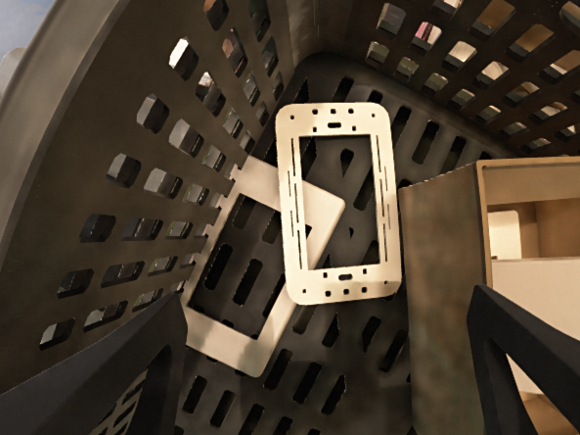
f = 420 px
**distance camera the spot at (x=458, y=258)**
0.150 m

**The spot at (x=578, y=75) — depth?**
0.142 m

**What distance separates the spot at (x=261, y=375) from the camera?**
0.250 m

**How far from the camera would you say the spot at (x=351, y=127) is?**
0.243 m

